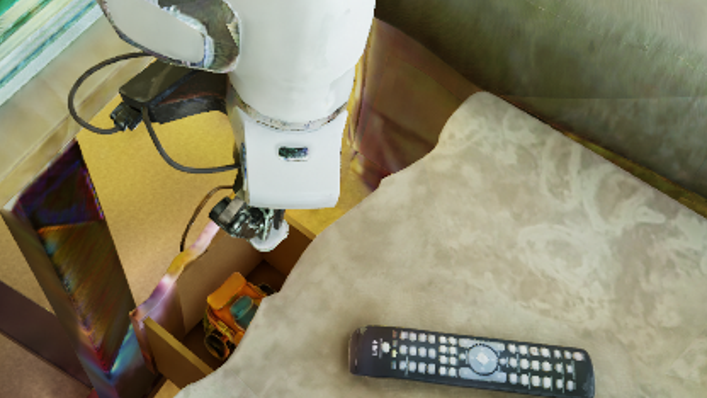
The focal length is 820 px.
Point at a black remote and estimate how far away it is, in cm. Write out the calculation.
Position in the image: (369, 351)
Opposite edges: (348, 348), (594, 377)
Size in the image = √((594 − 348)² + (377 − 348)²) = 248 px
True size ≈ 21.3 cm
Depth = focal length × true size / size in the image = 820 × 21.3 / 248 = 70.4 cm
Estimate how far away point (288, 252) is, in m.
0.915
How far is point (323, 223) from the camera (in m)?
1.489
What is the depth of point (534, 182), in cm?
84.3
